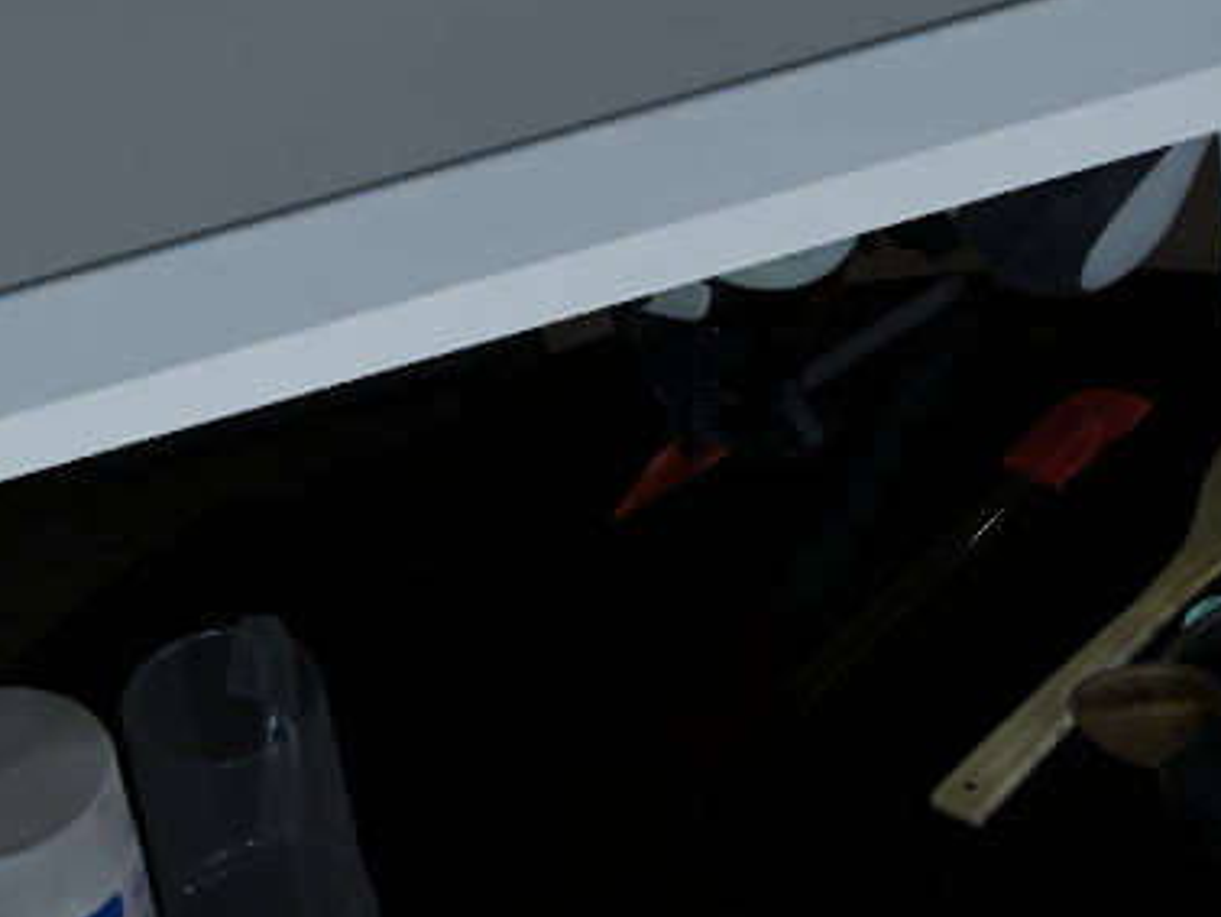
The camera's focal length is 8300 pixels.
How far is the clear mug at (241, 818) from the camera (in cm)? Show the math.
Actual size: about 8.7 cm
Edge pixels: (149, 842), (346, 793)
Size in the image = sqrt((346 - 149)^2 + (842 - 793)^2) = 203 px
Depth = focal length * actual size / size in the image = 8300 * 8.7 / 203 = 355.7 cm
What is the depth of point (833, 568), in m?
3.77
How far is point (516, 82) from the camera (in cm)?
187.2
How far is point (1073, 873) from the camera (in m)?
3.61
